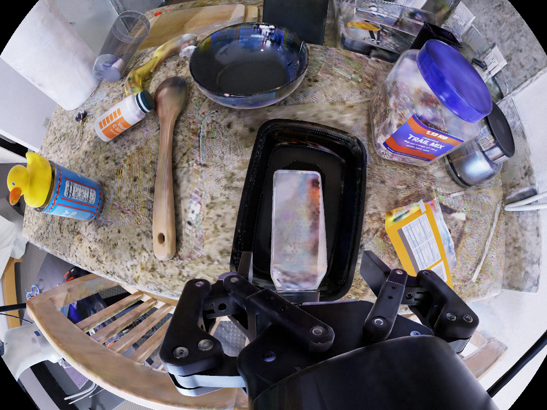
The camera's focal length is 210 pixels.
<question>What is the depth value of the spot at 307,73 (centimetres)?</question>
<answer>The camera is 33.1 centimeters from the spot at 307,73.</answer>
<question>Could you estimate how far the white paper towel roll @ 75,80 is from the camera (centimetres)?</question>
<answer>Approximately 26.2 centimeters.</answer>
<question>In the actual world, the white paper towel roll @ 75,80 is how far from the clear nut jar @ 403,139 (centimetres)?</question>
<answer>About 62.0 centimeters.</answer>
